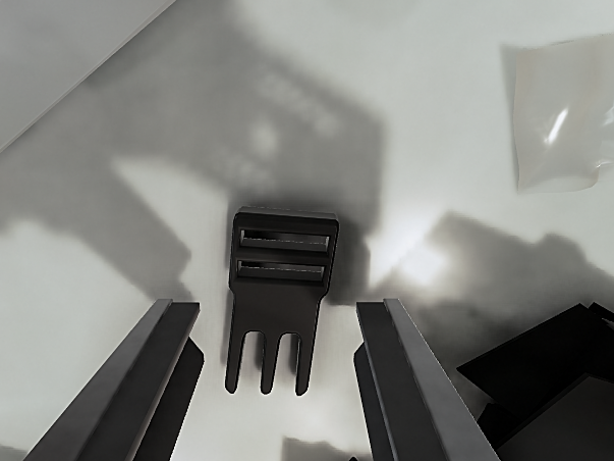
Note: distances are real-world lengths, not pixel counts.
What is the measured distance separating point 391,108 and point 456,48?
22 mm

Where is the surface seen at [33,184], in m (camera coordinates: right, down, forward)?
(-0.081, -0.014, 0.121)

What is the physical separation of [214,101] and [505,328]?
0.117 metres

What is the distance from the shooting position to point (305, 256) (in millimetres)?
120

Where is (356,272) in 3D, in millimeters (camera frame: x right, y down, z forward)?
(16, 13, 132)

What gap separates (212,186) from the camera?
0.400 ft

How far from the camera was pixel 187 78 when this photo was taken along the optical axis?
112mm

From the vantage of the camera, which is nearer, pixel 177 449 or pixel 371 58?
pixel 371 58

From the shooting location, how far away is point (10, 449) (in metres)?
0.154

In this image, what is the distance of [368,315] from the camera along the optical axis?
4.25 inches

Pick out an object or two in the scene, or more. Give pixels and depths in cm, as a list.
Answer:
- black buckle (276, 306): 12.5 cm

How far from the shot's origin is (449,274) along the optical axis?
0.435 ft

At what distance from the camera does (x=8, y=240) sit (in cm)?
12.7

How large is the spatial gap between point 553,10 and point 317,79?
0.063 metres

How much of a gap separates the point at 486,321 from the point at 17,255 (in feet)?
0.496

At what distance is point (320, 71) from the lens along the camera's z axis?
4.41 inches
